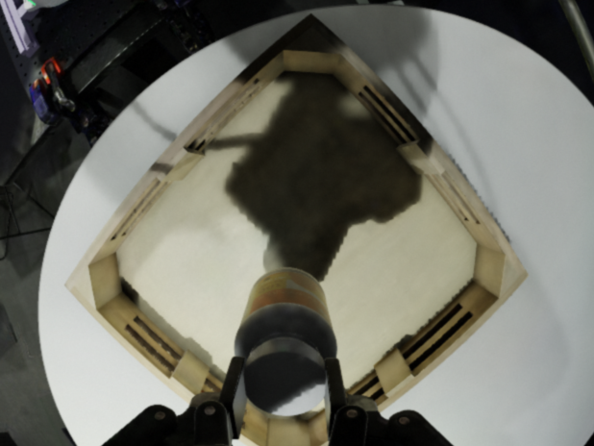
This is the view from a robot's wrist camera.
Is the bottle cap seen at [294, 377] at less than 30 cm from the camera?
yes

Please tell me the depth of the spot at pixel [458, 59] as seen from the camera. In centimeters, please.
around 26.7 cm

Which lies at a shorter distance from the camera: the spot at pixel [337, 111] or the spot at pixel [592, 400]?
the spot at pixel [337, 111]

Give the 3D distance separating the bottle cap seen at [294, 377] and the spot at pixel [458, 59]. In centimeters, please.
around 30.6 cm

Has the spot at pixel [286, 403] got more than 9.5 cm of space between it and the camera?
yes

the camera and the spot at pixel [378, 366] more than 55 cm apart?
no

